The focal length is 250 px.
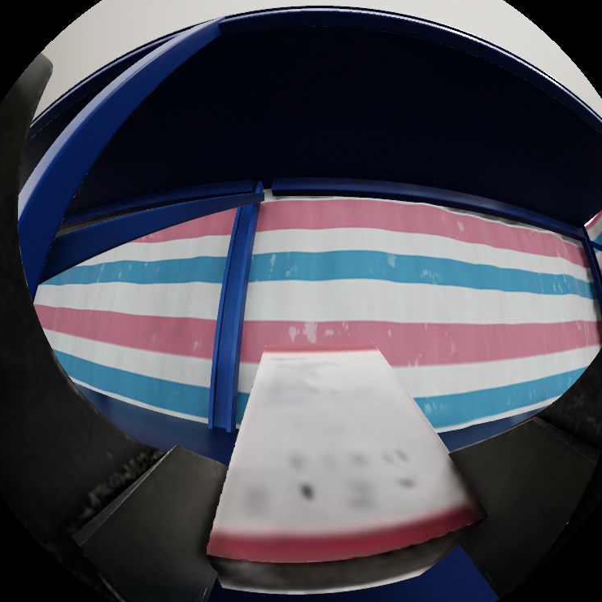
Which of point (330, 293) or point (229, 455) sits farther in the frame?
point (330, 293)

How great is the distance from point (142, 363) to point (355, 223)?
22.38 inches

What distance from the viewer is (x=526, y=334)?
41.6 cm

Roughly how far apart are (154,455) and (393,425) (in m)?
0.076

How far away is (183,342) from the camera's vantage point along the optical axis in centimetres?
47.5

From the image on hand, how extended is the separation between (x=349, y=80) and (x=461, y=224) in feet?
1.401

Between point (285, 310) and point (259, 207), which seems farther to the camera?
point (259, 207)

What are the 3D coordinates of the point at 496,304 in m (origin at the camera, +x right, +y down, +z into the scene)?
(0.444, 0.010, 0.441)

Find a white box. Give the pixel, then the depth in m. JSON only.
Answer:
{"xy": [310, 482], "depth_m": 0.056}

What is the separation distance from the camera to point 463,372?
0.399 m

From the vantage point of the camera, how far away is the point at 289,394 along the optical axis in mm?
99

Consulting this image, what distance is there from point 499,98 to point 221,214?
0.661m

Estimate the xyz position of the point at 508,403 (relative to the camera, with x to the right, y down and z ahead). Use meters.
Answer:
(0.453, 0.227, 0.376)

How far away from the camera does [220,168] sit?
496mm

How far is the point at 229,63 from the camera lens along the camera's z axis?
0.831 ft

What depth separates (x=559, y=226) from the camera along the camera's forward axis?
1.489ft

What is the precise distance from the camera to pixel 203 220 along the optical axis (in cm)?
57.3

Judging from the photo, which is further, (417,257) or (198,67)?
(417,257)
